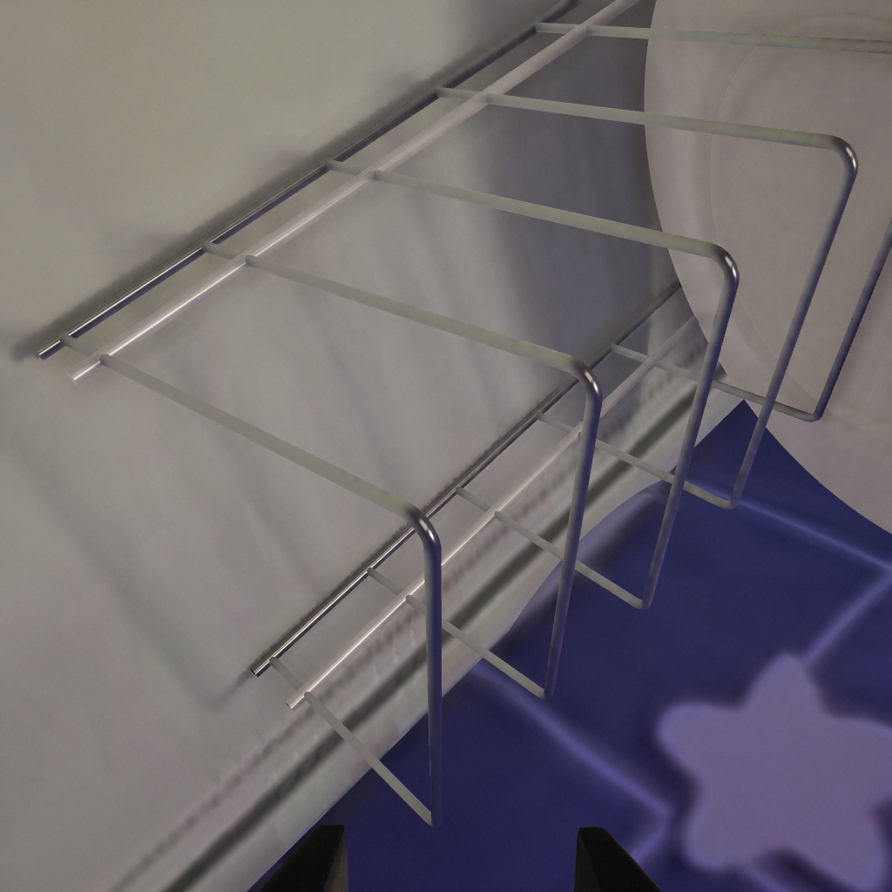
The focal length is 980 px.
[request] Left or right of the gripper: the metal wire plate rack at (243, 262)?
[reply] left
[request] Give the straight-line distance between the surface at (696, 378) and the tool tip.
[reply] 8.3 inches
[request] What's the horizontal offset of the surface at (678, 497) from the tool tip in this view?
[reply] 1.7 inches right
